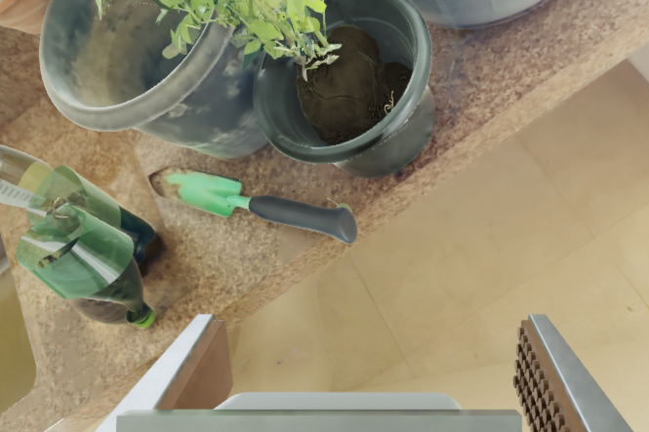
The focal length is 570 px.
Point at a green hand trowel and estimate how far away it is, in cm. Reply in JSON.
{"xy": [333, 221], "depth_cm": 65.4}
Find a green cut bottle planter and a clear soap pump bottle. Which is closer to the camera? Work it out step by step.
Green cut bottle planter: pixel (43, 254), depth ≈ 69.4 cm
Clear soap pump bottle: pixel (19, 176), depth ≈ 85.1 cm
Comparison: 69.4 < 85.1
Answer: green cut bottle planter
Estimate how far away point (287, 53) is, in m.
0.599
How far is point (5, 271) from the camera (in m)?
1.060
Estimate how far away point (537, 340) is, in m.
0.136
